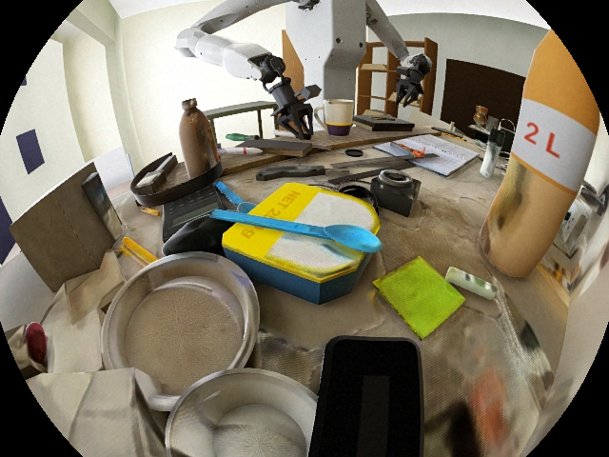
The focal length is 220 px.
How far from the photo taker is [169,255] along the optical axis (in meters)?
0.210

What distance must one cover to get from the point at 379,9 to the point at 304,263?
1.220m

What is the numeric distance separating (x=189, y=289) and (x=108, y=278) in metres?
0.126

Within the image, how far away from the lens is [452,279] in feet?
0.626

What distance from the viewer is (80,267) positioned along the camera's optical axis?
18.3cm

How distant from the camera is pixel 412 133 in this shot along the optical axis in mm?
677

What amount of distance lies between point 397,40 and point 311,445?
136.2 centimetres

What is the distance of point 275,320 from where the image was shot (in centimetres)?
17.9

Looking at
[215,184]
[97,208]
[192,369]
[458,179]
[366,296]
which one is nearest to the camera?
[192,369]

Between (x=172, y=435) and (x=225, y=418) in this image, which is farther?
(x=225, y=418)

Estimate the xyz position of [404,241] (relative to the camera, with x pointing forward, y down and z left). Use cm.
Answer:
(25.5, 1.6, -12.6)

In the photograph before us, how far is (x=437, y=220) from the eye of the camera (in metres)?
0.289

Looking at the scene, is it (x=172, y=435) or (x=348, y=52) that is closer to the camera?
(x=172, y=435)

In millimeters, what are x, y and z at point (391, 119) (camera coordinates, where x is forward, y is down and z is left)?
(691, -398, -318)

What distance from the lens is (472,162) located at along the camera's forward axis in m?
0.526

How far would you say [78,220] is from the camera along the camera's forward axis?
0.175 metres

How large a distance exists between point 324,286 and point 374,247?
5.5 cm
